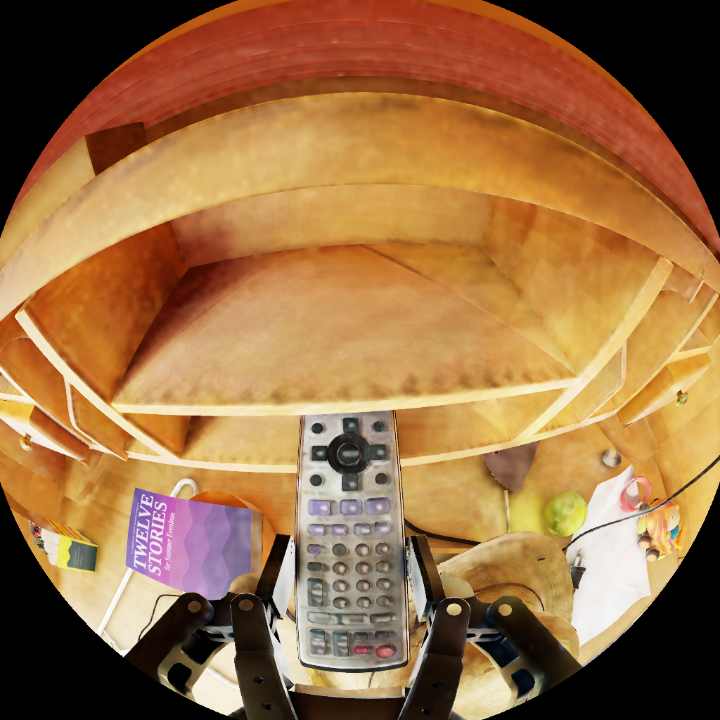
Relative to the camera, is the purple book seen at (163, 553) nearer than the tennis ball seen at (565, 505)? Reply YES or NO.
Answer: YES
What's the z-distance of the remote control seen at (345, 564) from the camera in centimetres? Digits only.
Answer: 9.2
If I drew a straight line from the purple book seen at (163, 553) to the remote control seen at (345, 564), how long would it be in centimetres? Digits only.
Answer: 24.1
